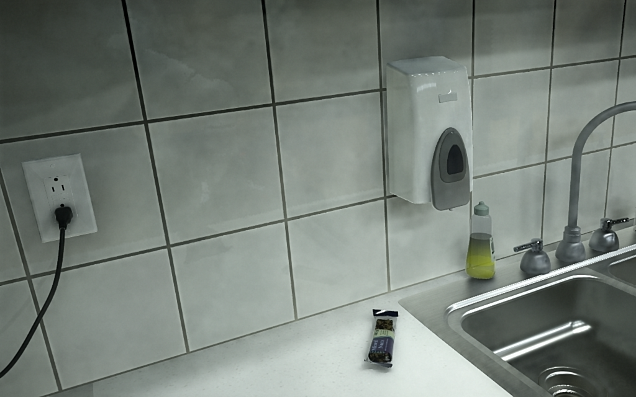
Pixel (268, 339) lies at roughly 92 cm from the camera.
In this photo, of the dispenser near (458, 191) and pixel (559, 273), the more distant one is pixel (559, 273).
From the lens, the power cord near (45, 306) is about 71 cm away.
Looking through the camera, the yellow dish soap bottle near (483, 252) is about 104 cm away.
